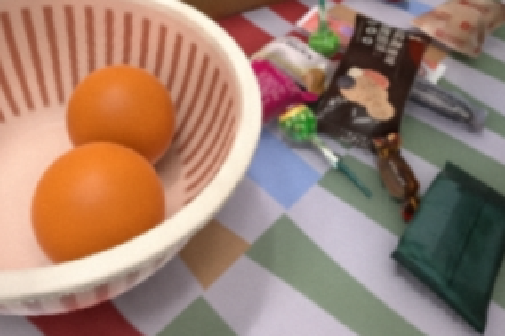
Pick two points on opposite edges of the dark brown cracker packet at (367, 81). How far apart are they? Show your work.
Physical size ≈ 5.4 cm
Edges: (336, 68), (408, 98)
Size in the image = √((408 - 336)² + (98 - 68)²) = 78 px
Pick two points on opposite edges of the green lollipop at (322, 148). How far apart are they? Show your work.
Physical size ≈ 7.5 cm
Edges: (284, 110), (371, 197)
Size in the image = √((371 - 284)² + (197 - 110)²) = 123 px
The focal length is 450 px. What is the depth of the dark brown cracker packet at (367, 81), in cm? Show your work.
Depth = focal length · physical size / size in the image = 450 · 5.4 / 78 = 31.2 cm
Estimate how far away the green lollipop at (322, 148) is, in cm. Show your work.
Depth = focal length · physical size / size in the image = 450 · 7.5 / 123 = 27.4 cm
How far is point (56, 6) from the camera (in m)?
0.27
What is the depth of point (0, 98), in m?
0.28
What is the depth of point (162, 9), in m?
0.26
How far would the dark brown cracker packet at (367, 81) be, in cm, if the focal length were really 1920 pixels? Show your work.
Depth = focal length · physical size / size in the image = 1920 · 5.4 / 78 = 132.9 cm
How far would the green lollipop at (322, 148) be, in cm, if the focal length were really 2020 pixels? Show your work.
Depth = focal length · physical size / size in the image = 2020 · 7.5 / 123 = 123.2 cm
